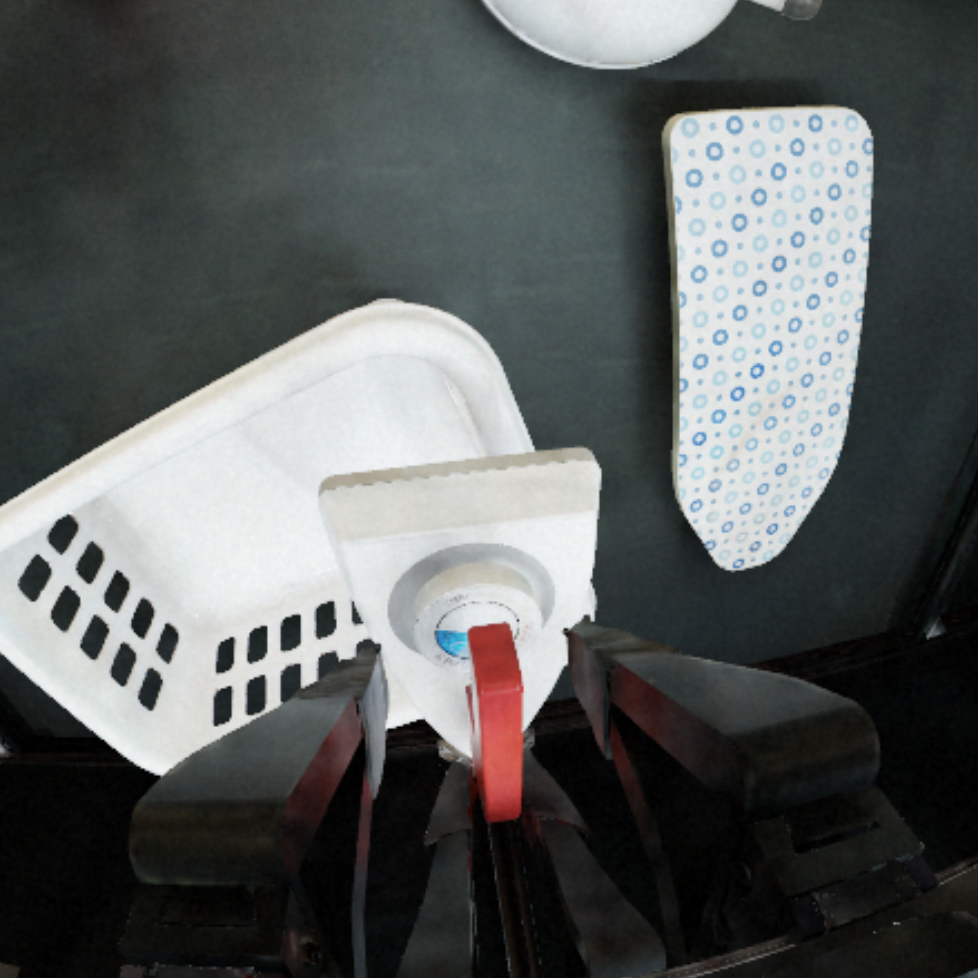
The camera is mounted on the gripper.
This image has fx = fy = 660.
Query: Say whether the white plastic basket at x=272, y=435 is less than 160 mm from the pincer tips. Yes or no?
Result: no
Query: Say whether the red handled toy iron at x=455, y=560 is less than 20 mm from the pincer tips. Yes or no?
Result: no
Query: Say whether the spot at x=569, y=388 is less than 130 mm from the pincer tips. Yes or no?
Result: no
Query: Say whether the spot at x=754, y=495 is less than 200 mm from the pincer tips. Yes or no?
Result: no
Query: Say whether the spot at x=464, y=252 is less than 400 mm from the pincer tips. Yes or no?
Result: yes
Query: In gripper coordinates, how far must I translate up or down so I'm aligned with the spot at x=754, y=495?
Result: down by 44 mm
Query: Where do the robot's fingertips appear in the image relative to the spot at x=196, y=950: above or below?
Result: above
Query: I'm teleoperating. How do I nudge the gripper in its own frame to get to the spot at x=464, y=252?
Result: right by 14 mm, up by 85 mm, forward by 199 mm
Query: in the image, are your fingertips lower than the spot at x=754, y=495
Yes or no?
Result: yes
